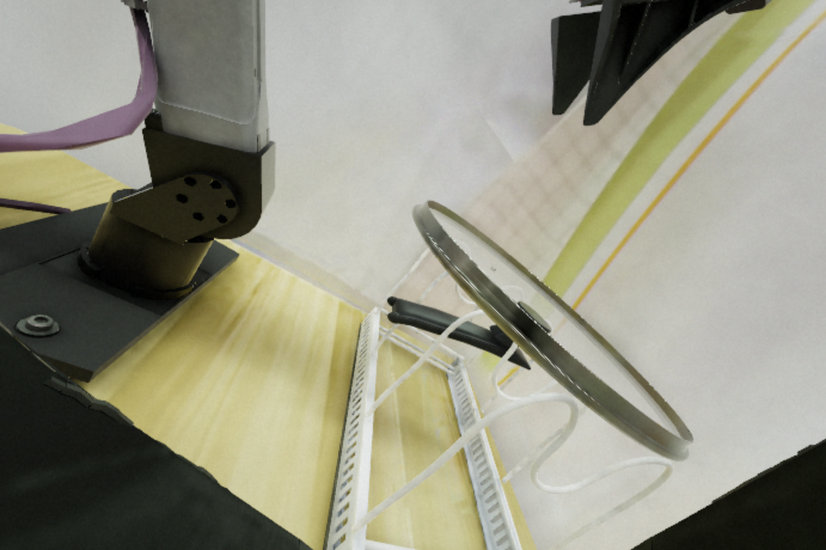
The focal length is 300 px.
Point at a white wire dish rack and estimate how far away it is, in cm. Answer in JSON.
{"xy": [478, 451], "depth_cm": 38.4}
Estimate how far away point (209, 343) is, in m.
0.27
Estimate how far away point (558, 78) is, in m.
0.31
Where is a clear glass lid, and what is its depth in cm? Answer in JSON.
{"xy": [585, 348], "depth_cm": 34.5}
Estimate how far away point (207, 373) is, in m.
0.24
